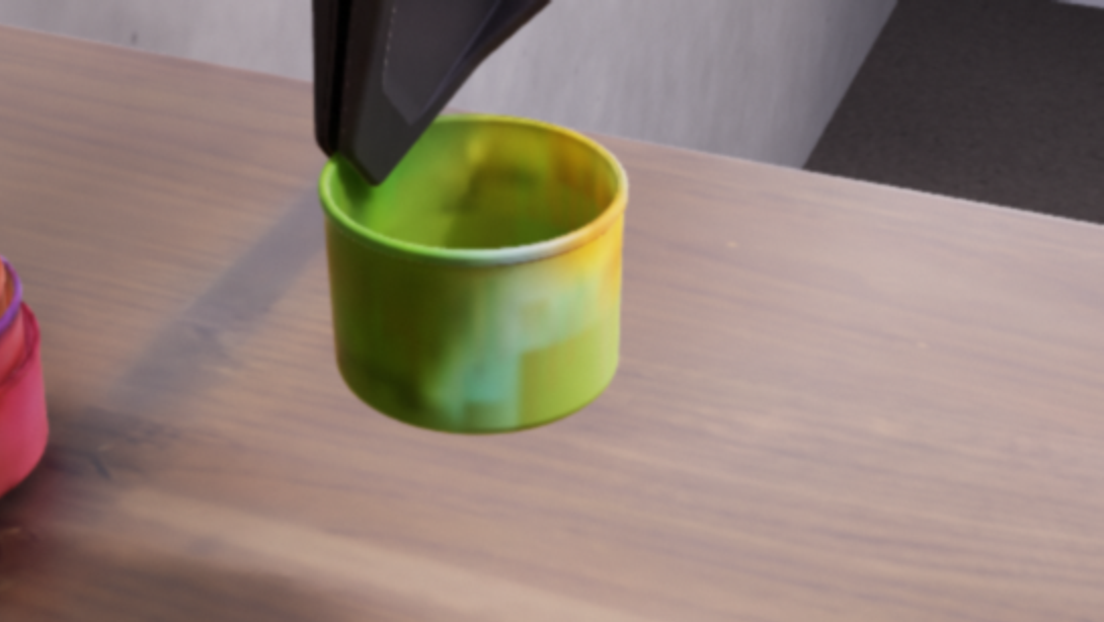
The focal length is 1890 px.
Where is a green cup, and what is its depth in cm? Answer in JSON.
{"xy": [531, 311], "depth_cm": 29.5}
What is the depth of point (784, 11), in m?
2.211
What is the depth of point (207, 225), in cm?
51.5
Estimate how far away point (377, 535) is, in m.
0.400
